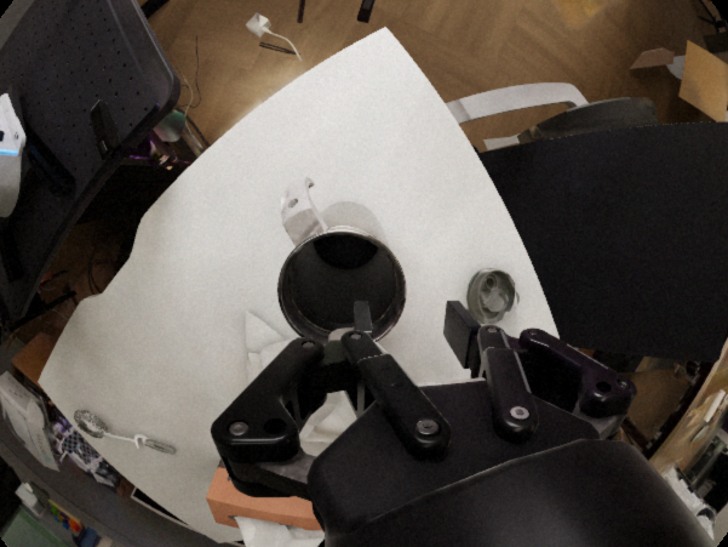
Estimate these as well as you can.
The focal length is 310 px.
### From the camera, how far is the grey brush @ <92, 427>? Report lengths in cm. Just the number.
47.1

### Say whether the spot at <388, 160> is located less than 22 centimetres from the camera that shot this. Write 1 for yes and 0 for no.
0

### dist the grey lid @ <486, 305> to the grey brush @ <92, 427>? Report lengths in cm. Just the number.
90.6

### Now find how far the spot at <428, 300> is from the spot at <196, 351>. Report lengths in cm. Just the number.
39.3

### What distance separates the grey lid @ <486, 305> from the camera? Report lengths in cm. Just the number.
43.4

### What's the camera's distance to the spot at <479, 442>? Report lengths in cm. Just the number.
6.6

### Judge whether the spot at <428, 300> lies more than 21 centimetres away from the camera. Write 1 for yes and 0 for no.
1

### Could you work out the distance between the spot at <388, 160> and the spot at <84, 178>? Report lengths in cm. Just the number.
43.6

